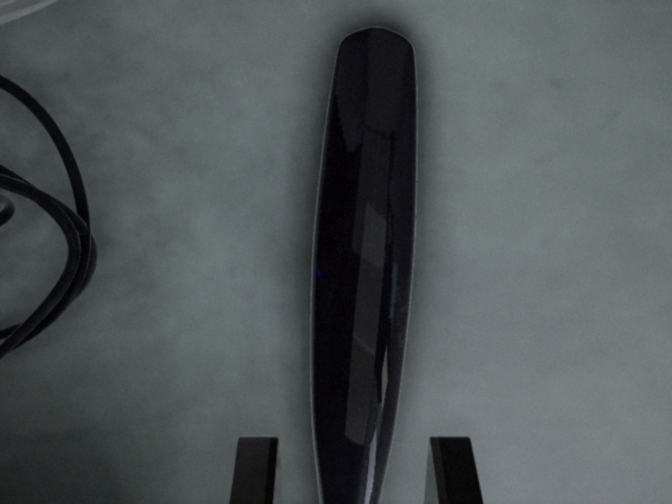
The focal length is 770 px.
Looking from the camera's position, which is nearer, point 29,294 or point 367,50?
point 367,50

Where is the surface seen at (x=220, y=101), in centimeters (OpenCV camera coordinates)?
(-2.0, -2.6, 13.3)

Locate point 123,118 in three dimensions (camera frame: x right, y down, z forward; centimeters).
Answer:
(-3.7, -2.3, 13.5)

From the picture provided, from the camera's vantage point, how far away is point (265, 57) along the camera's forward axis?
12.9cm

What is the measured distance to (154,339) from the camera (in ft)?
0.519

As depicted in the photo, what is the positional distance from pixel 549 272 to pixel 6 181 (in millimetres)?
98

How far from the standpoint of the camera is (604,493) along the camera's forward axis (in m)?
0.179

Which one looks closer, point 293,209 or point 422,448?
point 293,209

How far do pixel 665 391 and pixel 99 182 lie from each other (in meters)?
0.123

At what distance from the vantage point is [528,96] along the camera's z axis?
13.2cm

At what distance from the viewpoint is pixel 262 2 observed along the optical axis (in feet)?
0.408

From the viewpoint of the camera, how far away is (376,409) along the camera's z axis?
0.146m

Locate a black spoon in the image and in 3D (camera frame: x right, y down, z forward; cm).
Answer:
(362, 87), at (0.4, -2.7, 12.5)

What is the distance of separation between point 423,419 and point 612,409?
4.1 centimetres

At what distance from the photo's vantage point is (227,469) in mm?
176

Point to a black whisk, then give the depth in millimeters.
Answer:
[76, 277], 120 millimeters

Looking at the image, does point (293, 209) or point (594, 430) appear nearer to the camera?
point (293, 209)

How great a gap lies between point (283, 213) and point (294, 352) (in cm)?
3.2

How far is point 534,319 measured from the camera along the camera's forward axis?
15.5 cm
